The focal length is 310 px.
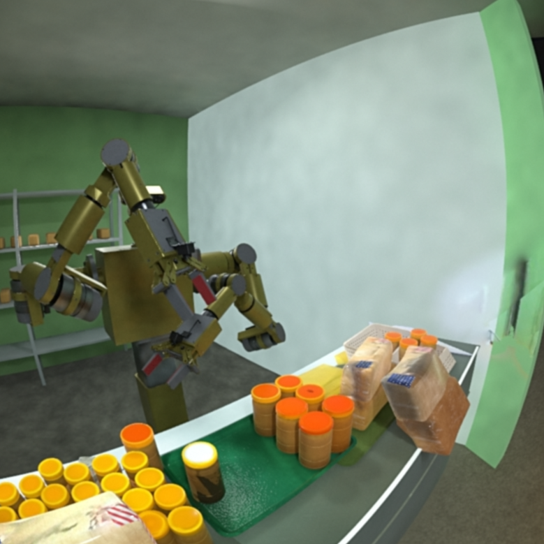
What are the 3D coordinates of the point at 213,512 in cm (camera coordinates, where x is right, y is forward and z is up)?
(-12.6, 50.0, -49.8)

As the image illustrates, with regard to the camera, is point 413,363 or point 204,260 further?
point 204,260

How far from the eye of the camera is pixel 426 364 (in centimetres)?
70.6

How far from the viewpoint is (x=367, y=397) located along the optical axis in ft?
2.33

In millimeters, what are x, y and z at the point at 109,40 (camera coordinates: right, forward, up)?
(-1050, 1364, 1421)

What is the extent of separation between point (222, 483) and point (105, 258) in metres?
0.67

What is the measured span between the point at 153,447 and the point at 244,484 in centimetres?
21.3

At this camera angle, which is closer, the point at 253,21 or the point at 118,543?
the point at 118,543

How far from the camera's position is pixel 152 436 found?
57.1 centimetres

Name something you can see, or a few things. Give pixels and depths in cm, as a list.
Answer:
- orange capped jar [312,447]: 60.2 cm
- white topped jar [200,486]: 50.7 cm

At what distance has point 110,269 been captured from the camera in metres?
0.83

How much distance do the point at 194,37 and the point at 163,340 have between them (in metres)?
1.78

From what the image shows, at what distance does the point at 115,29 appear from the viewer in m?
1.27

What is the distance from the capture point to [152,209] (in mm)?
517

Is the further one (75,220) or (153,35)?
(153,35)

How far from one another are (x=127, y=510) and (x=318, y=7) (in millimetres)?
2030

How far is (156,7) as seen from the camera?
1.14 meters

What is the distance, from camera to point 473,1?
90.0 centimetres
